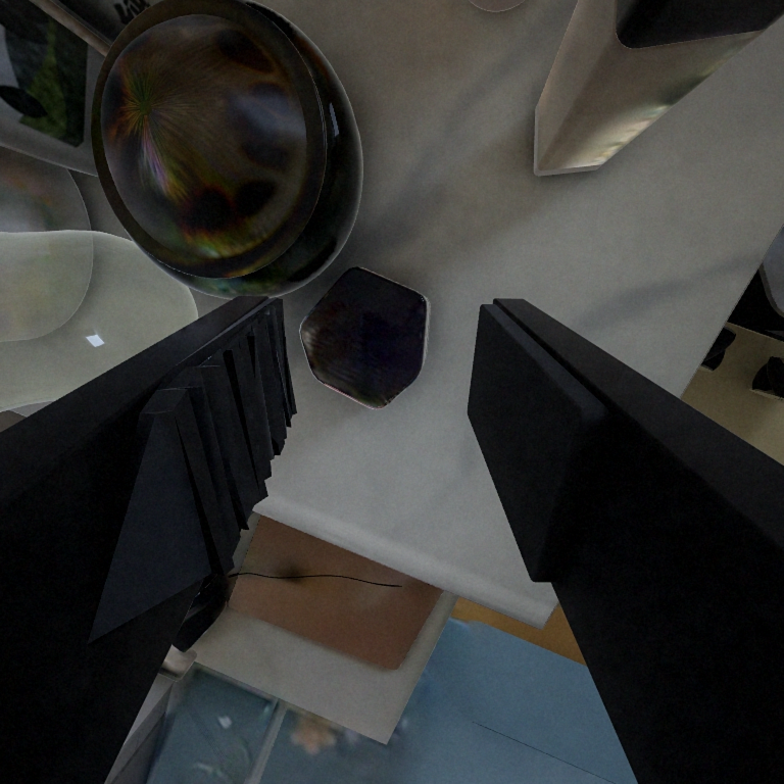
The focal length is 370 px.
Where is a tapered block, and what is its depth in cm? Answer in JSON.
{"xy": [582, 114], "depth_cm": 10.1}
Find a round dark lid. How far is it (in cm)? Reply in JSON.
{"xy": [180, 96], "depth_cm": 9.8}
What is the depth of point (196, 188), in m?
0.108
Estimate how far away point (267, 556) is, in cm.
40.3
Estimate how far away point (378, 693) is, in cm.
42.8
